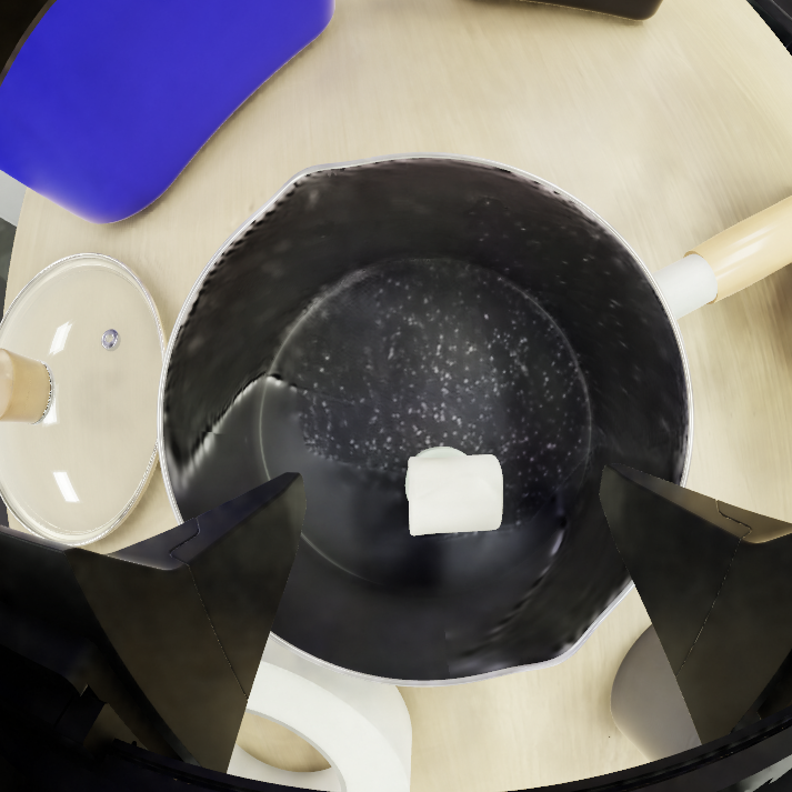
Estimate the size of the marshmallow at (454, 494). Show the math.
True size ≈ 3.0 cm
Edge pixels: (408, 496), (502, 493)
Size in pixels = √((502 - 408)² + (496 - 493)²) = 94 px
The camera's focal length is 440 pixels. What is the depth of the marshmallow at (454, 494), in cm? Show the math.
Distance from the camera = focal length · true size / size in pixels = 440 · 3.0 / 94 = 14.0 cm
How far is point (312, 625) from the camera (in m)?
0.122
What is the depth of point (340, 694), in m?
0.132
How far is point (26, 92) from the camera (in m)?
0.091
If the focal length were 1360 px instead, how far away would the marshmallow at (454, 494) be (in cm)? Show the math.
Distance from the camera = focal length · true size / size in pixels = 1360 · 3.0 / 94 = 43.4 cm
